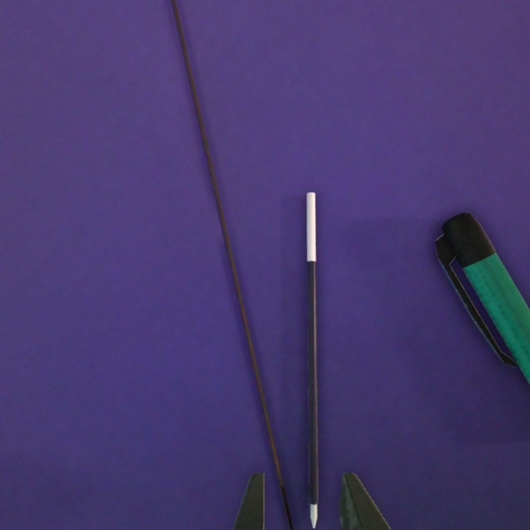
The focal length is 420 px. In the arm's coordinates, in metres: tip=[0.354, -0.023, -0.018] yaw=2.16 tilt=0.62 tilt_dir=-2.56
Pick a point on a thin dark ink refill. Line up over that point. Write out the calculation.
Thin dark ink refill: at (314, 374)
Going straight down, the gripper lands at: (295, 460)
Offset right in the picture ≈ 0.006 m
Offset up in the picture ≈ 0.027 m
Picture right, in the arm's axes = (cos(yaw), sin(yaw)) = (cos(2.16), sin(2.16)) = (-0.556, 0.831)
Picture up, in the arm's axes = (-sin(yaw), cos(yaw)) = (-0.831, -0.556)
Move = offset right * picture right + offset up * picture up = 0.006 * (-0.556, 0.831) + 0.027 * (-0.831, -0.556) = (-0.026, -0.010) m
Goal = tip + move = (0.354, -0.023) + (-0.026, -0.010) = (0.328, -0.033) m
Length of the move = sqrt((-0.026)^2 + (-0.010)^2) = 0.028 m
Lined up already (within 0.02 m)? 0.028 >= 0.02, so no
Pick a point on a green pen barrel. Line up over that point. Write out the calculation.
Green pen barrel: at (473, 250)
Going straight down, the gripper lands at: (295, 460)
Offset right in the picture ≈ 0.057 m
Offset up in the picture ≈ 0.067 m
Picture right, in the arm's axes = (cos(yaw), sin(yaw)) = (cos(2.16), sin(2.16)) = (-0.556, 0.831)
Picture up, in the arm's axes = (-sin(yaw), cos(yaw)) = (-0.831, -0.556)
Move = offset right * picture right + offset up * picture up = 0.057 * (-0.556, 0.831) + 0.067 * (-0.831, -0.556) = (-0.087, 0.010) m
Goal = tip + move = (0.354, -0.023) + (-0.087, 0.010) = (0.267, -0.013) m
Length of the move = sqrt((-0.087)^2 + 0.010^2) = 0.088 m
Lined up already (within 0.02 m)? 0.088 >= 0.02, so no
